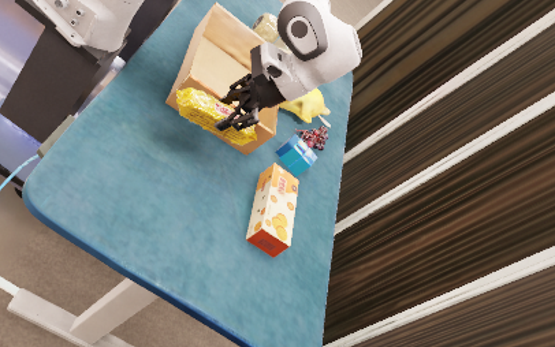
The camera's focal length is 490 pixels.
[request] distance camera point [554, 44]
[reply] 1.68 m
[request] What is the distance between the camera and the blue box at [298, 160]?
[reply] 1.37 m
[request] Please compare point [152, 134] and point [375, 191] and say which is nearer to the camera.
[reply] point [152, 134]
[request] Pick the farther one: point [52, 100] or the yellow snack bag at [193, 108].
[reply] point [52, 100]
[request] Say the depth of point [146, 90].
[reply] 1.17 m
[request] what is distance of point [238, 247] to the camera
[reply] 1.10 m
